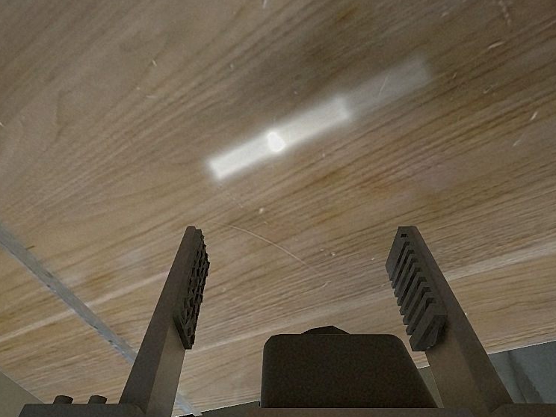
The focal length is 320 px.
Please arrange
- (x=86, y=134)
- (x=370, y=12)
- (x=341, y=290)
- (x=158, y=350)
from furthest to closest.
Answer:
(x=341, y=290)
(x=86, y=134)
(x=370, y=12)
(x=158, y=350)

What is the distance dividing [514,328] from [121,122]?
1.250 feet

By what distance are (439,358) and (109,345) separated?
0.40 m

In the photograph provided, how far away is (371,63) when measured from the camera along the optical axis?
0.657 ft

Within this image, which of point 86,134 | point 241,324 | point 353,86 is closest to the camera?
point 353,86

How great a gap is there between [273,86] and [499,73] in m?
0.14

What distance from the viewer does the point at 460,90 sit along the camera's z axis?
202mm

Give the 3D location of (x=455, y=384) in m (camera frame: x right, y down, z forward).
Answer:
(0.051, 0.050, 0.092)

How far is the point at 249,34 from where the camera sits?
0.657 ft

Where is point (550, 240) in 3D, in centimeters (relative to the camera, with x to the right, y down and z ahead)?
(20.9, 2.4, 24.6)

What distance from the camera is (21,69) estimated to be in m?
0.23

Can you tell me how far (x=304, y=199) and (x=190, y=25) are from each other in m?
0.14

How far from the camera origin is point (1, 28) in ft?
0.71

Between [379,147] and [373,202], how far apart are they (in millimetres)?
44

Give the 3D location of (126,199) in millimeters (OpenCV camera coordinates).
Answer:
(-129, -8, 273)

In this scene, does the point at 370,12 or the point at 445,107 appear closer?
the point at 370,12

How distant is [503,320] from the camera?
292mm

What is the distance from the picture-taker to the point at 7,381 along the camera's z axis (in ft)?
4.35

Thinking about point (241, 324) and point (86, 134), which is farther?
point (241, 324)

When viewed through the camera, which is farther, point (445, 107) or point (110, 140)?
point (110, 140)

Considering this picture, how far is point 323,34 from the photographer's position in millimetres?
196

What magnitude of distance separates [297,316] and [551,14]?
0.29m

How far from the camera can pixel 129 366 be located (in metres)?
0.40
